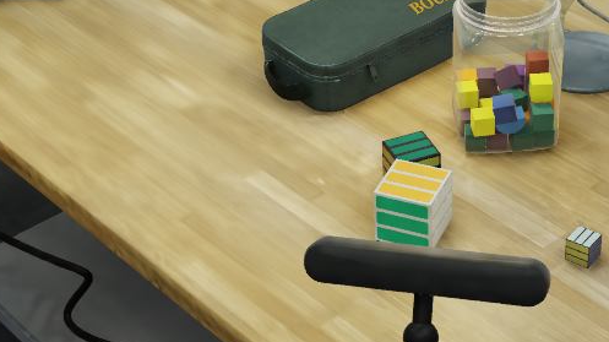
Between the dark green case at (338, 53) and the small puzzle cube at (588, 240), the one that comes first in depth is the small puzzle cube.
Between the clear jar at (483, 33) and pixel (49, 48), the greater distance from the camera belongs to pixel (49, 48).
Pixel (428, 259) appears at a camera distance of 1.07m.
The camera sees pixel (382, 70) at a depth of 1.98m.
The distance from the camera to pixel (411, 30) is 1.99m.
The camera depth at pixel (570, 311) is 1.64m.
The z-distance from the camera to pixel (385, 68) is 1.98m.
